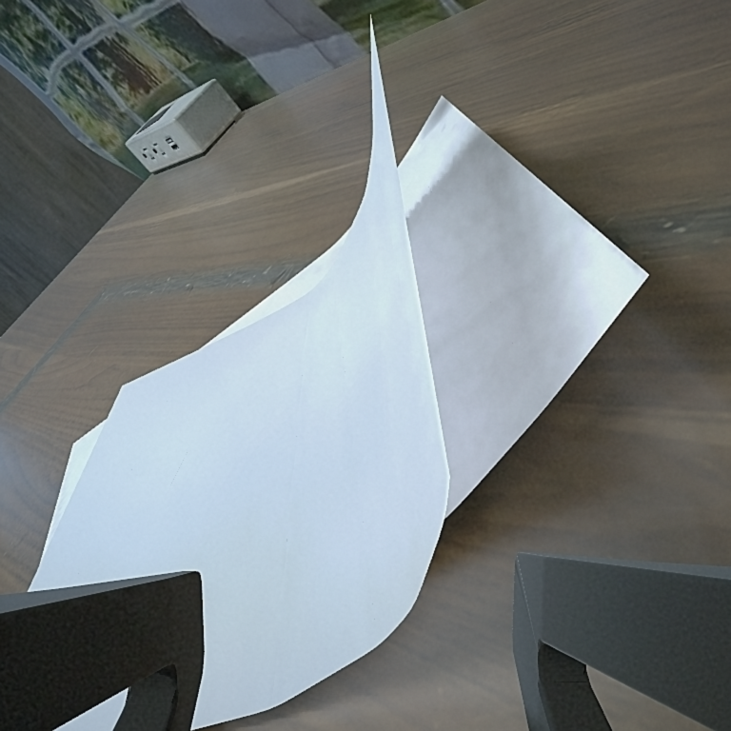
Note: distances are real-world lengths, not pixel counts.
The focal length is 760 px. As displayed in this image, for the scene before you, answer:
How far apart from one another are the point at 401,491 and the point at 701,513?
71 millimetres

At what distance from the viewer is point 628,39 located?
1.192ft

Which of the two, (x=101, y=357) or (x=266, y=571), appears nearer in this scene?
(x=266, y=571)

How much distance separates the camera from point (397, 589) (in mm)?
180

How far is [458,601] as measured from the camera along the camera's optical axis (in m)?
0.20

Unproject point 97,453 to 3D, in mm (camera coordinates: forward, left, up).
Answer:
(394, 140, -46)

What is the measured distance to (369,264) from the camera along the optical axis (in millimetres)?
296

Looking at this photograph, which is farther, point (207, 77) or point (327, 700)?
point (207, 77)

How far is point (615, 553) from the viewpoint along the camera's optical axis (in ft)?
0.60

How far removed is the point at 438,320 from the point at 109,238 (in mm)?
629

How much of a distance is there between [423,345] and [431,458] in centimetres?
2.5

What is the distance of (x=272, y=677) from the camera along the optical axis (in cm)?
21.8

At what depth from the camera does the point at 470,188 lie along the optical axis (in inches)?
11.78

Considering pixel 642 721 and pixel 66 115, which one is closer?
pixel 642 721

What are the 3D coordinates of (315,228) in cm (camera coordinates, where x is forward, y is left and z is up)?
(45.3, 3.0, 8.2)

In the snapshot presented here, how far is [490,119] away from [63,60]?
716 mm

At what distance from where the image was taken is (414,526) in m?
0.17
